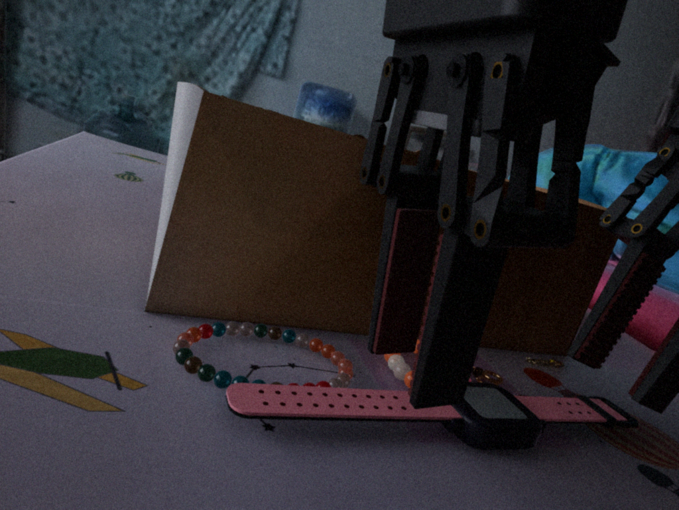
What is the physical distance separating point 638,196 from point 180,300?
26.4cm

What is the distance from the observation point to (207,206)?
25.4 cm

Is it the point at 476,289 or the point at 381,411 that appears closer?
the point at 476,289

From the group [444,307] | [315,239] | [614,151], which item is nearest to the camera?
[444,307]

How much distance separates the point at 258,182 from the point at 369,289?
95 mm

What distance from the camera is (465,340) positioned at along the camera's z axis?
0.19m

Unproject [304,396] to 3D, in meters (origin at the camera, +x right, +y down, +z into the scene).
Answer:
(-0.015, 0.058, 0.204)

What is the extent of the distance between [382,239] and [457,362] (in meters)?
0.06

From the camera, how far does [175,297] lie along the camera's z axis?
0.27 m

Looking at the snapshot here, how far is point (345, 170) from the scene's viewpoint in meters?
0.27

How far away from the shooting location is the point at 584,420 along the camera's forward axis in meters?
0.26

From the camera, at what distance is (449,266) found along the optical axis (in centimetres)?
17.4

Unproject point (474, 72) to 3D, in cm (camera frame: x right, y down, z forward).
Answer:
(4.3, -5.8, 15.7)

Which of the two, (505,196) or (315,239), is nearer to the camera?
(315,239)

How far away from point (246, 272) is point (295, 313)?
0.04 meters

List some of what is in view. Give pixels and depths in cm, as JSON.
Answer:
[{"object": "multicolour bead bracelet", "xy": [189, 360], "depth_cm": 21.6}]

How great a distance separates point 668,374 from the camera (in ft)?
0.80

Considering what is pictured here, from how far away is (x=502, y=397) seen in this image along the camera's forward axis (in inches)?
9.84
